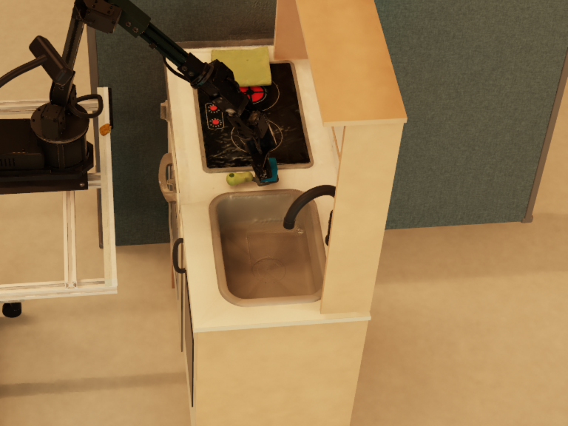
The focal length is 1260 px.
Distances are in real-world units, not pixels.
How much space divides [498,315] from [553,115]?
1.546 feet

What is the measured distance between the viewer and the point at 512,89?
2767mm

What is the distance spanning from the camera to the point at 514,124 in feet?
9.32

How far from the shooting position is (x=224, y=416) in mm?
2166

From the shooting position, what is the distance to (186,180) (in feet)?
7.10

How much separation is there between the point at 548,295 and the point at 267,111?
98.0 centimetres

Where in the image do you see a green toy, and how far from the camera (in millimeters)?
(231,181), 2148 millimeters

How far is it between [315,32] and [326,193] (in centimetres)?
29.6

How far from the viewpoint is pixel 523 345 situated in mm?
2822

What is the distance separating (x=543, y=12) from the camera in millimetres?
2631

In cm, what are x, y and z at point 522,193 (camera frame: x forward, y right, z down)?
(299.9, 56.8, -4.7)

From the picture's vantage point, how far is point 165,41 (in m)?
1.97

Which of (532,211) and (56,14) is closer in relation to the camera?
(532,211)

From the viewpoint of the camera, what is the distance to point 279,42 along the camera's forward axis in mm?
2357

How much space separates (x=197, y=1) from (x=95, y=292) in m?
0.71

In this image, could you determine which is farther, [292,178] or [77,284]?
[292,178]

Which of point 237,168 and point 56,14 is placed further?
point 56,14

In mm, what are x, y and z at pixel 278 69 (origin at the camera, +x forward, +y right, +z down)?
(2366, -10, -270)
